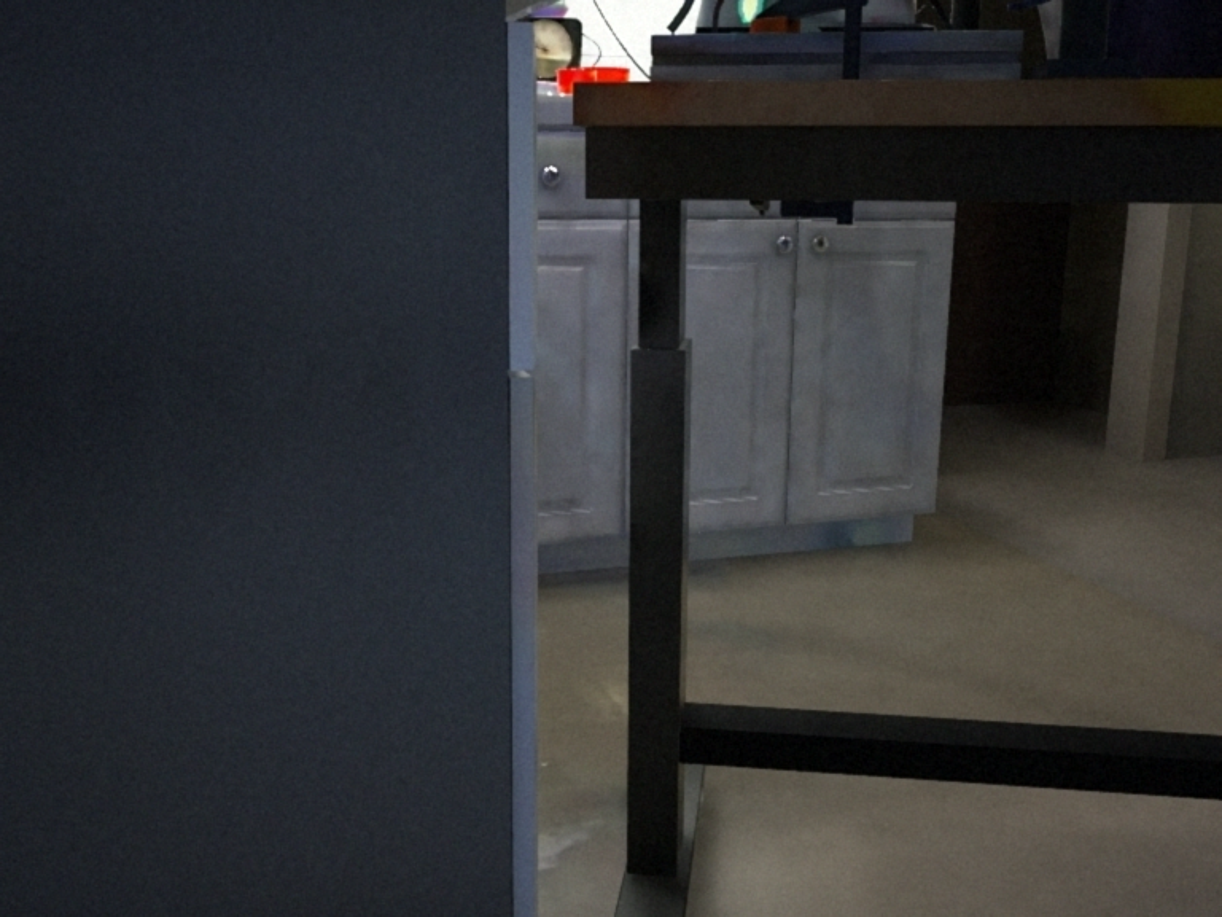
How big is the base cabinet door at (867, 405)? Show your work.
Physical size: about 60.8 cm
Opposite edges: (863, 518), (875, 220)
Apparent size = sqrt((875 - 863)^2 + (518 - 220)^2) = 298 px
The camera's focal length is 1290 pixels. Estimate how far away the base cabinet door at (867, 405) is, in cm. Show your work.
Depth = focal length * physical size / apparent size = 1290 * 60.8 / 298 = 263.2 cm
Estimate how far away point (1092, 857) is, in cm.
153.5
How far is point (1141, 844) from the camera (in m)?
1.56
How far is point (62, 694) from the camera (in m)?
0.56
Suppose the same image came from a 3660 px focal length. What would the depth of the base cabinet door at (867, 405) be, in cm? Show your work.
Depth = focal length * physical size / apparent size = 3660 * 60.8 / 298 = 746.7 cm
